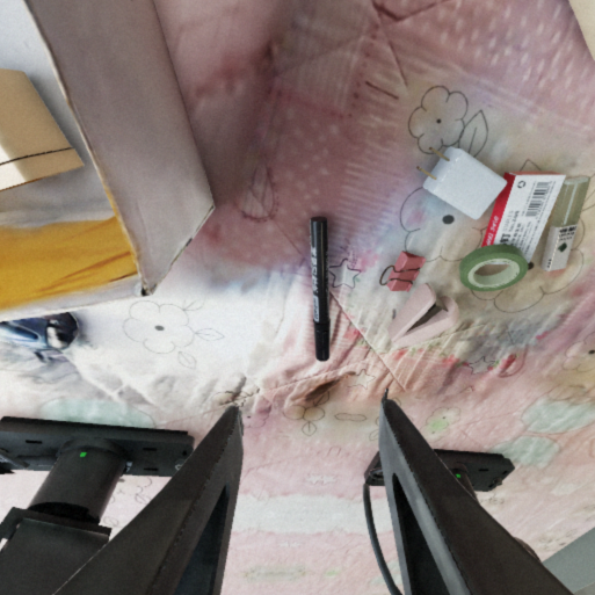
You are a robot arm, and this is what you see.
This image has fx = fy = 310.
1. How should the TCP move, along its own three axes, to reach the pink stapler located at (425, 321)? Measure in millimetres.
Using the gripper's own axes, the move from the fingertips to the pink stapler located at (425, 321) is 96 millimetres to the right, 74 millimetres down and 150 millimetres forward.
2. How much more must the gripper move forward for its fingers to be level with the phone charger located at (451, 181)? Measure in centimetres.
Something like 14.6 centimetres.
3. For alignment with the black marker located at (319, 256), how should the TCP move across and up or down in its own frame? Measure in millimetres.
The gripper should go 5 millimetres to the right and 12 millimetres down.
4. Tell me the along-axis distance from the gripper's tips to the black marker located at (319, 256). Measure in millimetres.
Roughly 148 millimetres ahead of the tips.
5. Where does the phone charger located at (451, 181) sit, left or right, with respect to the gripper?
Right, no doubt.
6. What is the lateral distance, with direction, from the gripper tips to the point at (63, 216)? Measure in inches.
My estimate is 6.1 inches to the left.
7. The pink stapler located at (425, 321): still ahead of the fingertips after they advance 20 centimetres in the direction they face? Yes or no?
no
